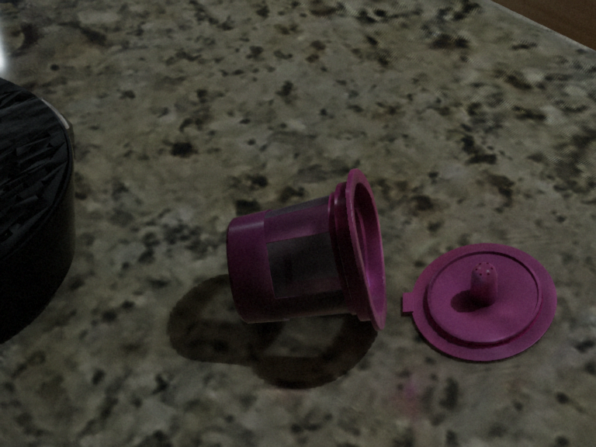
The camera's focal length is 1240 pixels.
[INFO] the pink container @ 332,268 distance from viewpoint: 38.2 centimetres
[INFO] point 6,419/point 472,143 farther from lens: point 472,143
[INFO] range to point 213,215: 45.0 centimetres
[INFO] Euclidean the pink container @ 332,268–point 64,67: 18.8 centimetres
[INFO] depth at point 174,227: 44.6 centimetres
